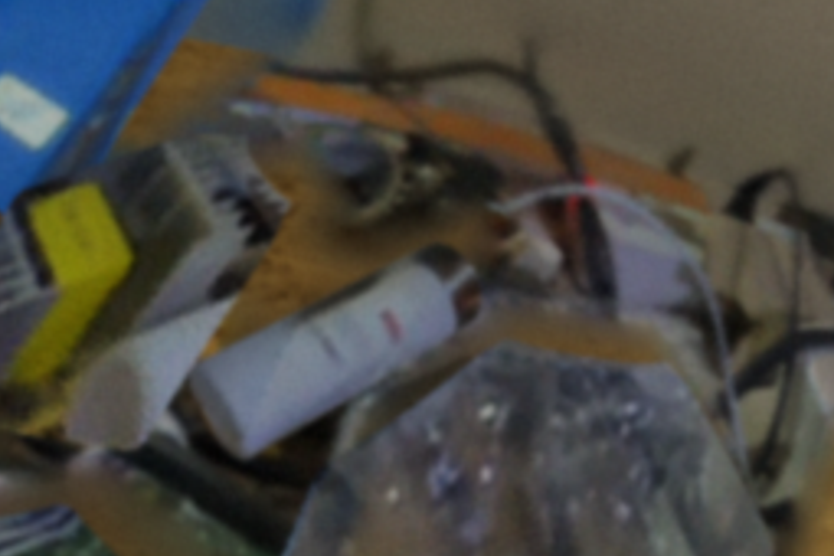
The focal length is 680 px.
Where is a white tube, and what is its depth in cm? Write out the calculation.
Position in the image: (397, 315)
Edge pixels: (203, 421), (477, 278)
Apparent size = √((477 - 203)² + (421 - 278)²) = 309 px
Real size ≈ 8.8 cm
Depth = focal length × real size / apparent size = 680 × 8.8 / 309 = 19.4 cm
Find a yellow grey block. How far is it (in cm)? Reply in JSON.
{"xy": [145, 253], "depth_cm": 14.5}
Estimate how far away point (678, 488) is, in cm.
15.2
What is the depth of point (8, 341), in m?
0.12
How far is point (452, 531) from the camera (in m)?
0.13
